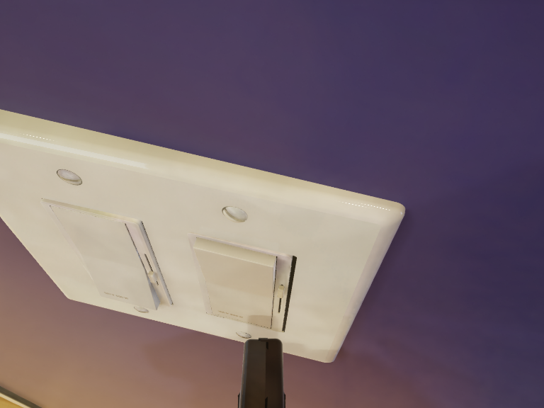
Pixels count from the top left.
(1) What's the hand-relative offset to the light switch paddle seen at (x=117, y=275)? Report lengths in mm. Answer in JSON. Use signs: + is right and down and forward.
Solution: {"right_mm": -53, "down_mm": -10, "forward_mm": 36}
(2) Determine whether the gripper is lined up with the surface at (x=178, y=290) to a tolerance of 10 mm. Answer in JSON.
Solution: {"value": false}
(3) What's the distance from the claw tips to the surface at (x=84, y=236)? Report lengths in mm. Answer in JSON.
Solution: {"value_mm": 70}
(4) How far should the hand move laterally to line up with the surface at (x=257, y=326)? Report lengths in mm. Answer in JSON. Positive means right.
Solution: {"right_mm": -3}
(5) Quick check: fingertips to the surface at (x=178, y=290), along the approach axis, how far? Report lengths in mm. Answer in JSON.
Solution: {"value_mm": 37}
(6) With 60 mm more along my pointing direction, would I still be short of the surface at (x=257, y=326)? Answer in JSON.
Solution: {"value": false}
